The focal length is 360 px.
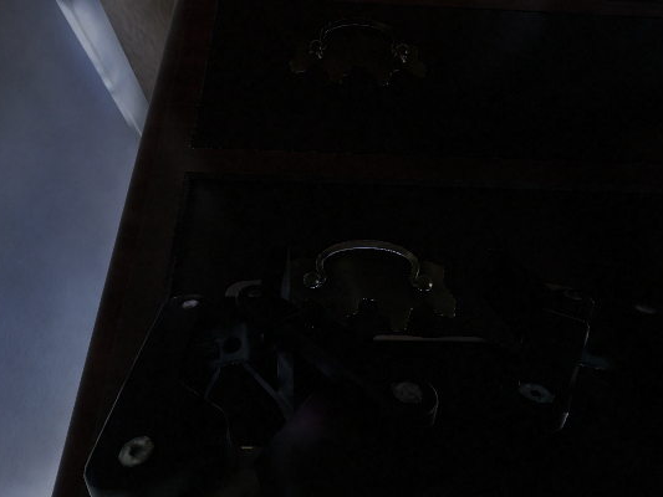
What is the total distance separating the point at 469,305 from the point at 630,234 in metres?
0.119

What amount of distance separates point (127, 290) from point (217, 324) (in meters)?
0.113

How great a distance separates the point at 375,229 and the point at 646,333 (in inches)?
5.37

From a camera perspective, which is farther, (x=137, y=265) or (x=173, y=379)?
(x=137, y=265)

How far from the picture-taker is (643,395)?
0.109m

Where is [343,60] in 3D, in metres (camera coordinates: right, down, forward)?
(0.009, -0.138, 0.265)

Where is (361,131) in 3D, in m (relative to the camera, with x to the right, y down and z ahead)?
(0.020, -0.078, 0.242)

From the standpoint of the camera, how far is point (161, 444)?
64mm

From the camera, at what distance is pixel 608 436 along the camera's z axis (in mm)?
72

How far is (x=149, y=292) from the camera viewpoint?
0.625 ft

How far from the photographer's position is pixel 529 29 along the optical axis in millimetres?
292

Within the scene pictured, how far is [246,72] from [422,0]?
0.159 metres

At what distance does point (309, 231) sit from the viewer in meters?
0.217

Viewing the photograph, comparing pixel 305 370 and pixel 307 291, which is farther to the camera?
pixel 307 291

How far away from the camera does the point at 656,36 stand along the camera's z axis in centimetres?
29.8

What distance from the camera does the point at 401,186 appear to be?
0.767 ft

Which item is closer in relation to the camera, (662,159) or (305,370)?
(305,370)
